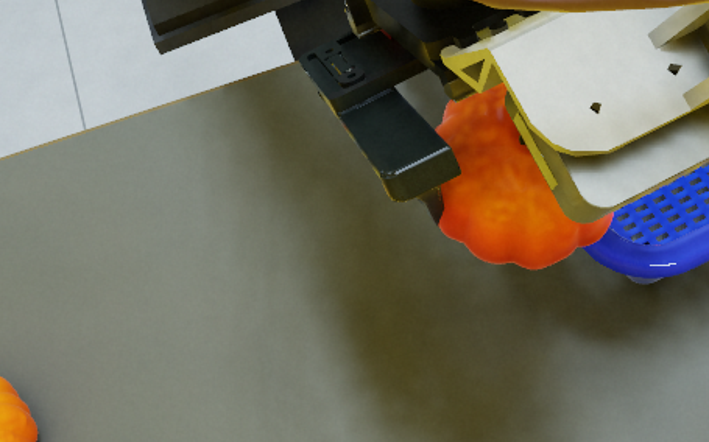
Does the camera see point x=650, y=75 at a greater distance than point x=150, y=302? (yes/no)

No

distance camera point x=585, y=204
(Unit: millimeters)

209

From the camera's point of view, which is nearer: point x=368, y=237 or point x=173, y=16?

point x=368, y=237

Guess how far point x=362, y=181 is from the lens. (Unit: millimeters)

569

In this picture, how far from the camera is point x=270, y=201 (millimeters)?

575

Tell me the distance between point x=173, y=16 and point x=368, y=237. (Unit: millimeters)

225

